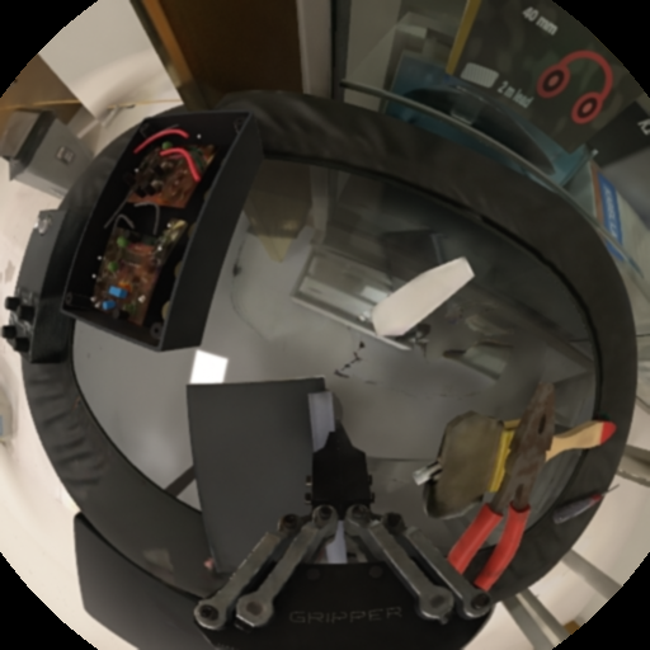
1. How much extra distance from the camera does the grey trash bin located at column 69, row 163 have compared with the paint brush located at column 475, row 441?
The grey trash bin located at column 69, row 163 is more remote from the camera than the paint brush located at column 475, row 441 by 40.7 cm.
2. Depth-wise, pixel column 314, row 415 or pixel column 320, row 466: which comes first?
Pixel column 314, row 415 and pixel column 320, row 466 differ in depth, and the closer of them is pixel column 320, row 466.
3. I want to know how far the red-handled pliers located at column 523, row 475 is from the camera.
The depth of the red-handled pliers located at column 523, row 475 is 12.5 cm.
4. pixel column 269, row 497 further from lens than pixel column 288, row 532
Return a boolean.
true
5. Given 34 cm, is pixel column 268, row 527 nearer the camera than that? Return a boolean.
true
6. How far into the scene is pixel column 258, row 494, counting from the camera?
The distance from the camera to pixel column 258, row 494 comes out to 14.0 cm.
